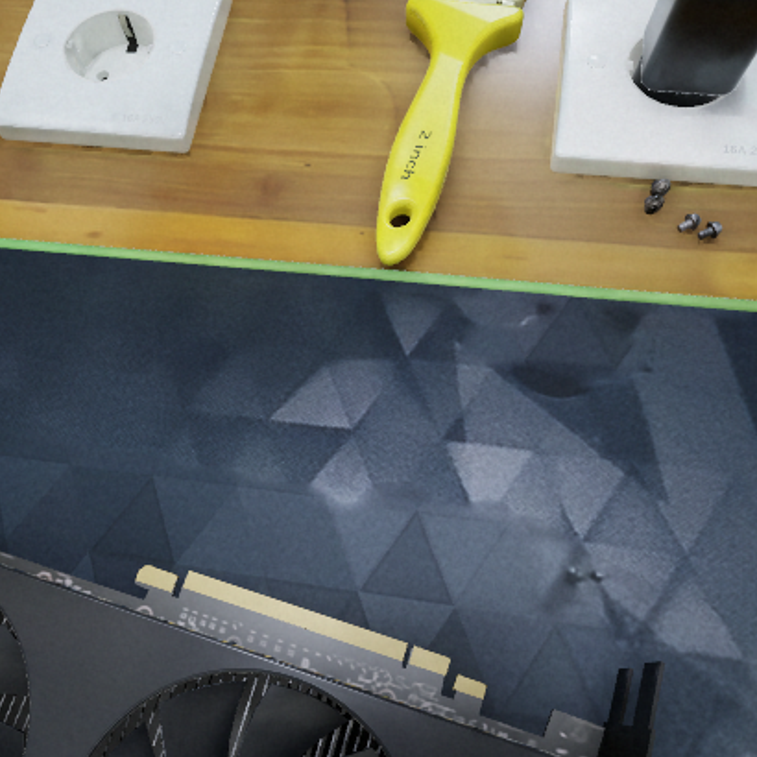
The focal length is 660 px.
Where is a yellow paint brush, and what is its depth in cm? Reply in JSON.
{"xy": [462, 8], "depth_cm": 26.1}
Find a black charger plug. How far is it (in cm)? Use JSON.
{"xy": [732, 8], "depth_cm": 20.5}
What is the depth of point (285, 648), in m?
0.197
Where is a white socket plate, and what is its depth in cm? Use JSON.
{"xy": [137, 43], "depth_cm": 29.3}
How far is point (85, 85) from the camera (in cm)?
26.9
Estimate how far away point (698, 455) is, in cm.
20.6
